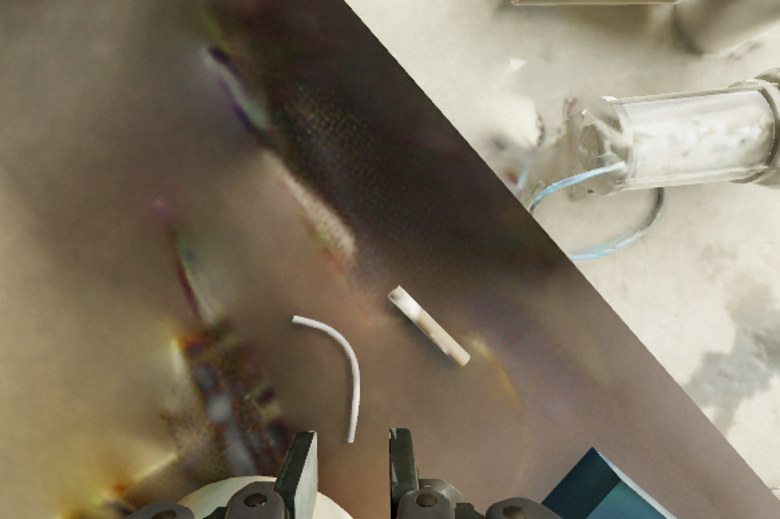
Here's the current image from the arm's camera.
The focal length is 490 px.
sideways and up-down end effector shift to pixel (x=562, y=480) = Right 3 inches; down 1 inch.
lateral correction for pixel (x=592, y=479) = Right 3 inches.
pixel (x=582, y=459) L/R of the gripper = Right.
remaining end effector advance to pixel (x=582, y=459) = 1 inch.
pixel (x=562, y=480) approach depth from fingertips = 1 inch.
